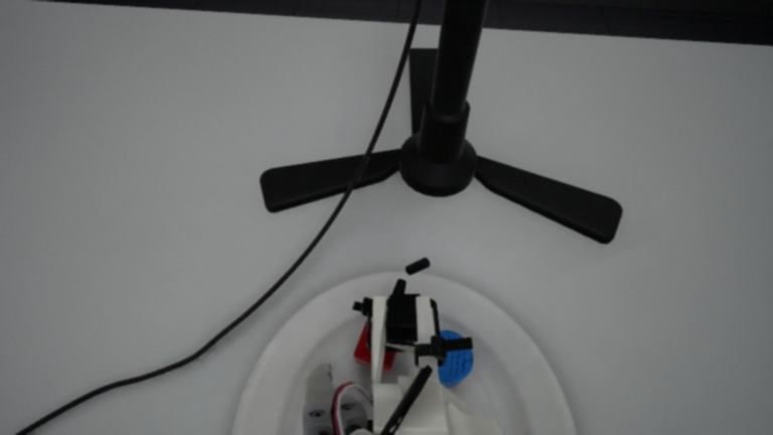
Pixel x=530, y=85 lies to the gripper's right.
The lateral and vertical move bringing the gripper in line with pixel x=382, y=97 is 0.002 meters left and 0.186 meters up.
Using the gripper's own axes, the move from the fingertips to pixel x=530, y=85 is 0.139 meters right, 0.200 meters up and 0.157 meters forward.
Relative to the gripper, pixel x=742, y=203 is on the right.
